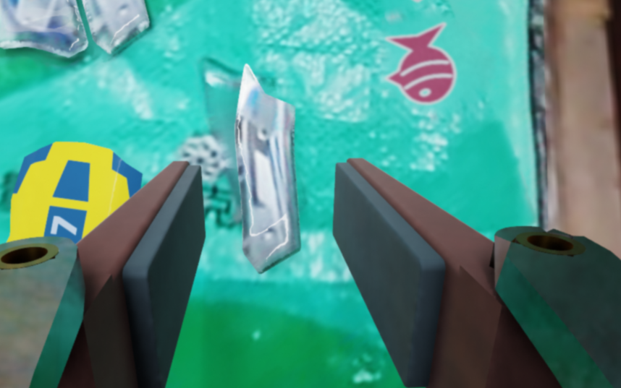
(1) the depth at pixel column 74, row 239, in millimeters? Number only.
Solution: 132
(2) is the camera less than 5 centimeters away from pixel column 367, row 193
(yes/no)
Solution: No
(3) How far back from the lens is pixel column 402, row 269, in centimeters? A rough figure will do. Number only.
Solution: 6
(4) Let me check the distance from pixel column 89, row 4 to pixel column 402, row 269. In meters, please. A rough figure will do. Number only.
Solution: 0.15
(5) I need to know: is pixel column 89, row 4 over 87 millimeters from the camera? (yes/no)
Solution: Yes
